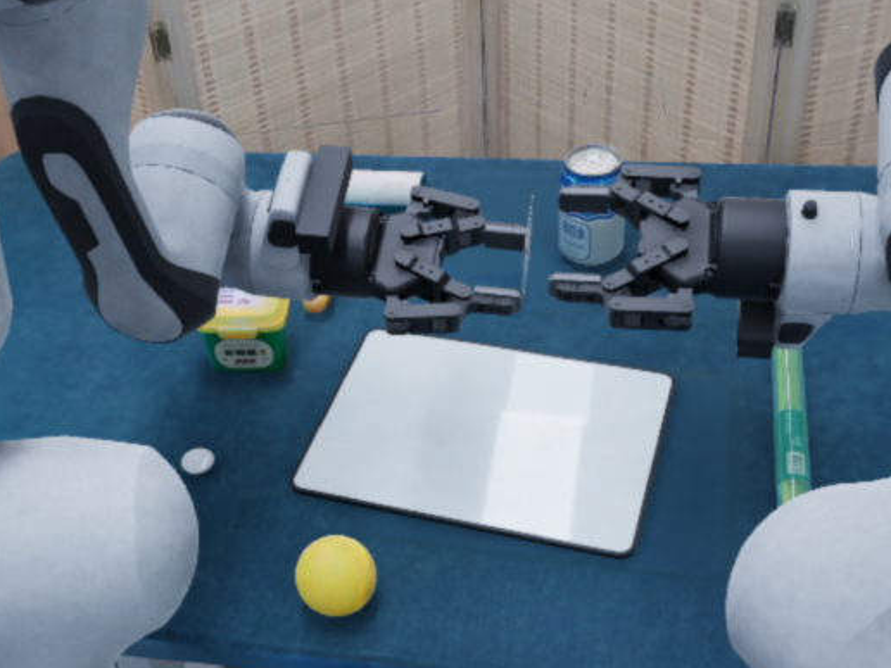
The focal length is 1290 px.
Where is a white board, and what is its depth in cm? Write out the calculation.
Position in the image: (551, 418)
Endpoints: (329, 402), (655, 468)
Size in pixels = sqrt((655 - 329)^2 + (468 - 402)^2) = 333 px
Actual size ≈ 30.0 cm
Depth = focal length * actual size / size in pixels = 1290 * 30.0 / 333 = 116.2 cm
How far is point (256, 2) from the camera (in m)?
1.61
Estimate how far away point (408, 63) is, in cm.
179.4
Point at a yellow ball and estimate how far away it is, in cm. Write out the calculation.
Position in the image: (337, 582)
Endpoints: (295, 575), (375, 575)
Size in pixels = 375 - 295 = 80 px
Actual size ≈ 6.3 cm
Depth = focal length * actual size / size in pixels = 1290 * 6.3 / 80 = 101.6 cm
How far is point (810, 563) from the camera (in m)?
0.54
